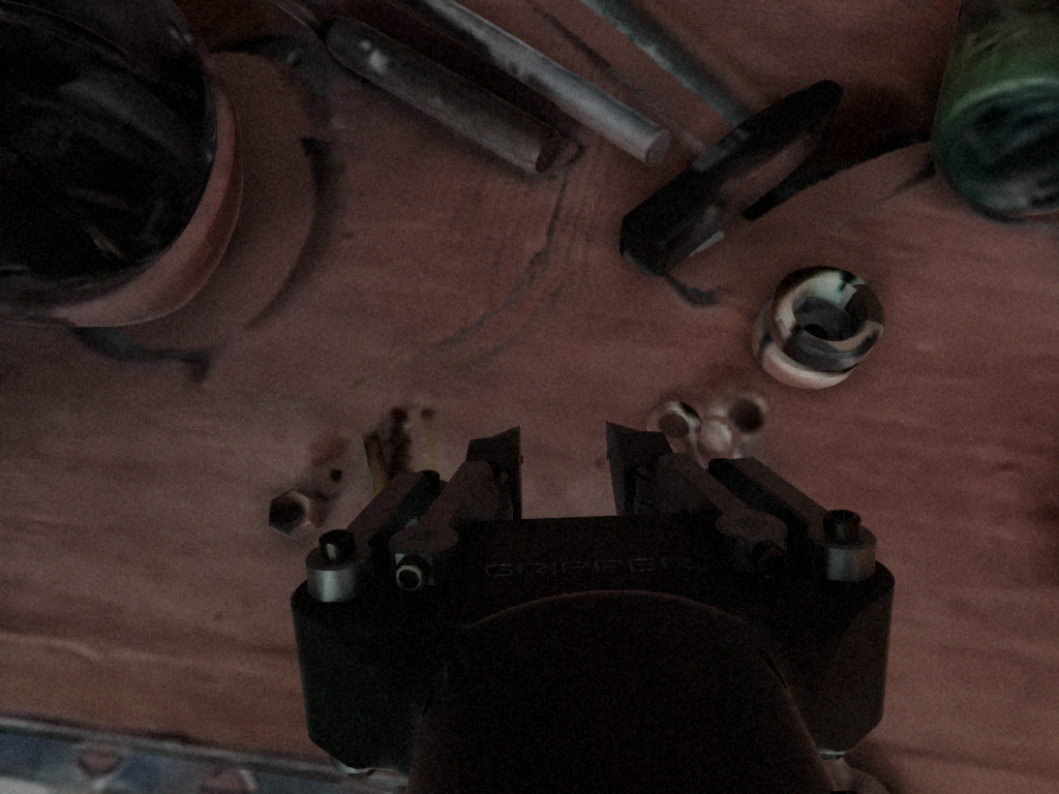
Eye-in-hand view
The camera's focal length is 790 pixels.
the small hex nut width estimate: 0.02 m.
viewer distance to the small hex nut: 0.26 m.
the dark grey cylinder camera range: 0.32 m.
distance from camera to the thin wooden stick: 0.27 m.
